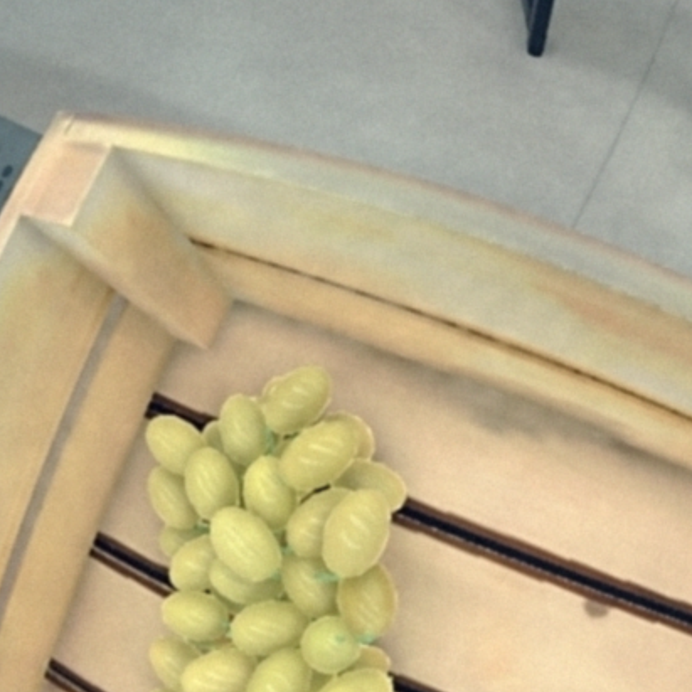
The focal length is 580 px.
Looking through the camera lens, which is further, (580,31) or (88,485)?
(580,31)

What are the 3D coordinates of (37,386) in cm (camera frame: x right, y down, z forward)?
(-10.2, 1.2, 17.4)

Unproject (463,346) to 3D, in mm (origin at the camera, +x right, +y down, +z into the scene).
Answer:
(42, 0, 207)

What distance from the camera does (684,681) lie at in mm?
203

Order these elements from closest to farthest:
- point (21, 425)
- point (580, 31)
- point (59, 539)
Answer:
point (21, 425), point (59, 539), point (580, 31)

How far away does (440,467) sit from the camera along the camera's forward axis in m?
0.241

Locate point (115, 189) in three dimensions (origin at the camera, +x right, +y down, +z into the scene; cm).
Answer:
(-6.4, -4.6, 15.3)

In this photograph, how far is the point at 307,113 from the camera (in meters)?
0.865

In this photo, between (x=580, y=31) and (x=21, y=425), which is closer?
(x=21, y=425)

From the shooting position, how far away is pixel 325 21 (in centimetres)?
92.1

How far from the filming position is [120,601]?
0.774ft

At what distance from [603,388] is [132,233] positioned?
0.530 feet

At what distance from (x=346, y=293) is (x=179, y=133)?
83 mm

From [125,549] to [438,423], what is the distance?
0.503ft

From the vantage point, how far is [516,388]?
0.230m

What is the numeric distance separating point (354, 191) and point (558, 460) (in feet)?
0.527

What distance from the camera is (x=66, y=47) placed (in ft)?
3.240

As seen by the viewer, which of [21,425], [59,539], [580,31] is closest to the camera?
[21,425]

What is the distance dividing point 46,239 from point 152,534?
148 millimetres

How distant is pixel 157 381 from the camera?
0.263 meters

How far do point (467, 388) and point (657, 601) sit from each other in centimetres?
13.1

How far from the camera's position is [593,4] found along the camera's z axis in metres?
0.888
